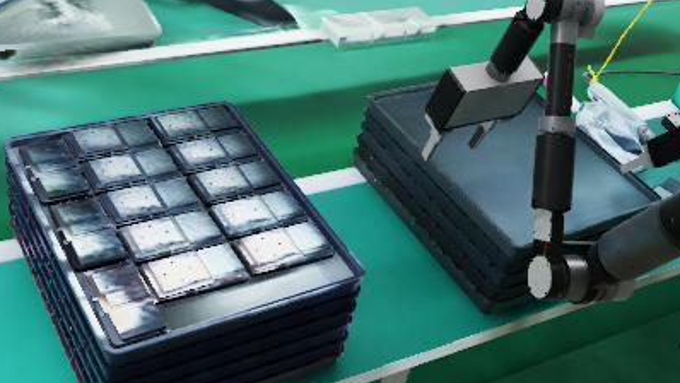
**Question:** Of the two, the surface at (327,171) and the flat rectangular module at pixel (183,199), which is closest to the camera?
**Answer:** flat rectangular module at pixel (183,199)

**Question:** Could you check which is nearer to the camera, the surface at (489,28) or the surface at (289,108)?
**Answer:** surface at (289,108)

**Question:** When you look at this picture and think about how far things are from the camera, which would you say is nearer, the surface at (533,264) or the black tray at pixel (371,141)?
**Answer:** surface at (533,264)

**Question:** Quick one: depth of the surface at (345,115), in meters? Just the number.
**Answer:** 1.76

